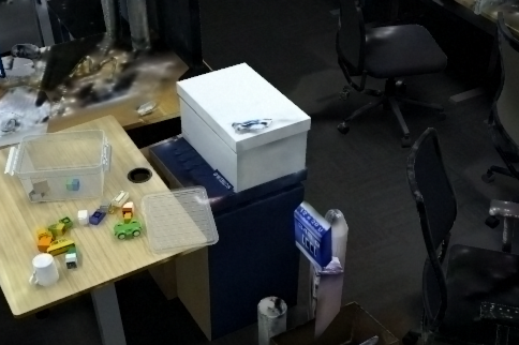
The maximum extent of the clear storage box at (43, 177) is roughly 0.38 meters.
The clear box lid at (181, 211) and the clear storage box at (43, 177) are 0.50 meters apart.
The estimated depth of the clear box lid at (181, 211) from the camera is 2.73 meters.
